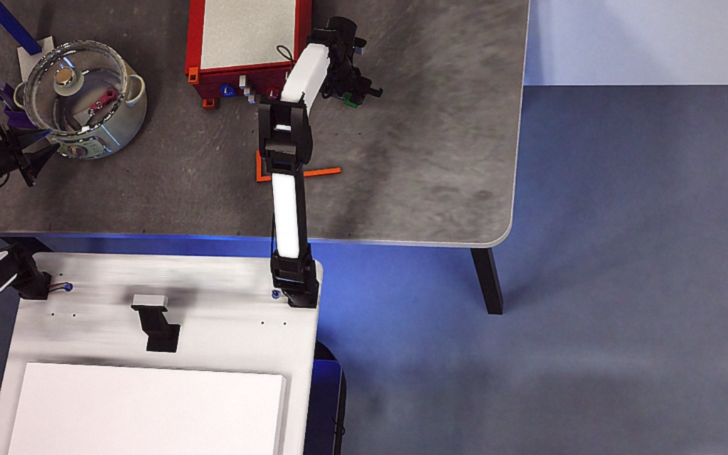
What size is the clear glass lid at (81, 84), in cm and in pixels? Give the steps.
True size ~ 23.6 cm
Opposite edges: (26, 112), (122, 64)
Size in the image = sqrt((122 - 26)**2 + (112 - 64)**2) = 107 px
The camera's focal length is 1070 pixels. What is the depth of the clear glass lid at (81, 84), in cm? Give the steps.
Depth = focal length * true size / size in the image = 1070 * 23.6 / 107 = 236.0 cm
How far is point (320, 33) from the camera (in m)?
2.073
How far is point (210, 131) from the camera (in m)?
2.403
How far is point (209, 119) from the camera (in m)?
2.415
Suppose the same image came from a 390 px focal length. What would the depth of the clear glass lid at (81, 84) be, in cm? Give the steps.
Depth = focal length * true size / size in the image = 390 * 23.6 / 107 = 86.0 cm
